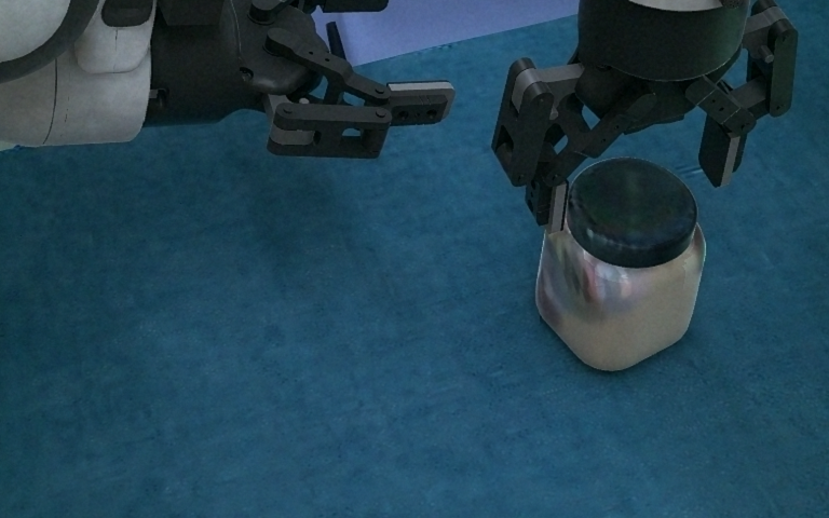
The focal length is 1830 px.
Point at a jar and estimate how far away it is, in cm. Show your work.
Position in the image: (652, 307)
Endpoints: (535, 291), (696, 298)
Apparent size = sqrt((696 - 535)**2 + (298 - 291)**2) = 161 px
Real size ~ 8.6 cm
Depth = focal length * real size / apparent size = 1830 * 8.6 / 161 = 97.8 cm
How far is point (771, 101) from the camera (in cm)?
88.1
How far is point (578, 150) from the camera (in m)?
0.85
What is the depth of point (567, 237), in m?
0.94
